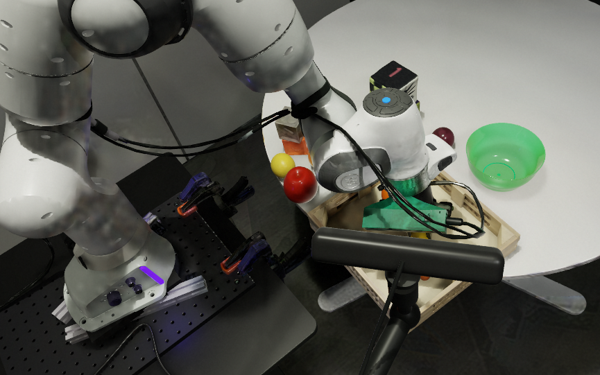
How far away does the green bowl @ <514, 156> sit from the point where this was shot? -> About 1066 mm
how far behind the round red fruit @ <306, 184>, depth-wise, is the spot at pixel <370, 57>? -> About 302 mm
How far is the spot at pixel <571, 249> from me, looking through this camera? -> About 938 mm
